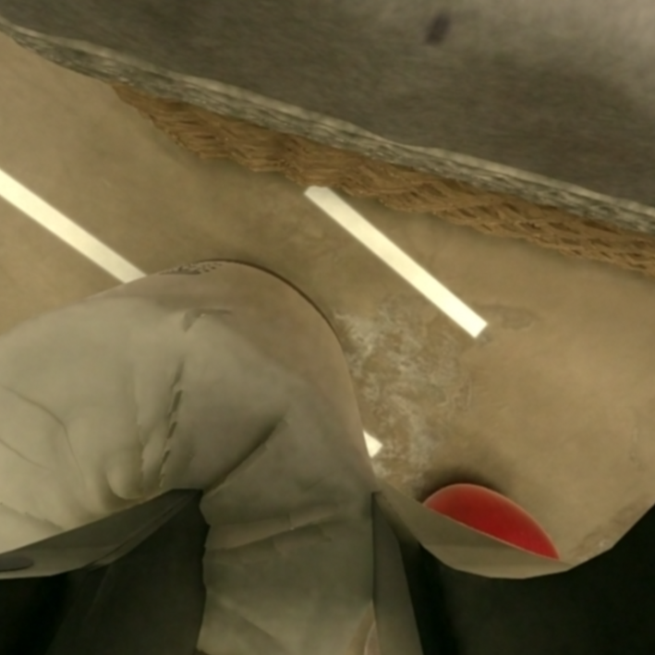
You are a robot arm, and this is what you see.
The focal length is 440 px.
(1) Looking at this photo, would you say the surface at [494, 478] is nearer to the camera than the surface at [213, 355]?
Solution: no
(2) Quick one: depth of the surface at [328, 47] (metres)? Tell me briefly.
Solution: It's about 0.061 metres away.
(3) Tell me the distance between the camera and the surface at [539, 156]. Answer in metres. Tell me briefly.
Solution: About 0.081 metres.
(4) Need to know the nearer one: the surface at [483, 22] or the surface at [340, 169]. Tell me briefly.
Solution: That's the surface at [483, 22].
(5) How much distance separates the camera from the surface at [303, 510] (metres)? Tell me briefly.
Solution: Close to 0.100 metres.
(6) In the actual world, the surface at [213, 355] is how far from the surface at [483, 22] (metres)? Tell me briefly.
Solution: ~0.069 metres
